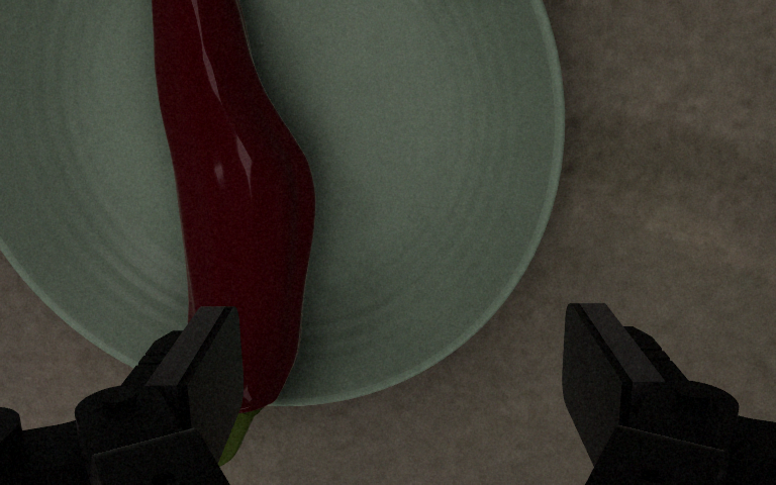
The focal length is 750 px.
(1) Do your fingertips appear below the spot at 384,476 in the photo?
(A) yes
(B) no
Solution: (B)
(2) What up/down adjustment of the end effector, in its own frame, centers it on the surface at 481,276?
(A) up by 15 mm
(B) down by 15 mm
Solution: (B)
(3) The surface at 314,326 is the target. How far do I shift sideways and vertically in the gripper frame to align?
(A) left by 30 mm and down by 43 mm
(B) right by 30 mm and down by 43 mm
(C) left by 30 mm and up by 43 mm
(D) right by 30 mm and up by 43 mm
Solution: (A)
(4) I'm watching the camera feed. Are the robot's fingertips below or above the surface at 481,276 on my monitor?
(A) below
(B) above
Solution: (A)
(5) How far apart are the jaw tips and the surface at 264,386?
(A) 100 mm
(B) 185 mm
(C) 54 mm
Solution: (A)
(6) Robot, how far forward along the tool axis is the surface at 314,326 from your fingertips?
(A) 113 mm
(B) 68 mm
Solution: (A)
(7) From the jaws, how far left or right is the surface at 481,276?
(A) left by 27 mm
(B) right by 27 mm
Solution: (B)
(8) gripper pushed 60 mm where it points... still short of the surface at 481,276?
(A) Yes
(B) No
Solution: (A)
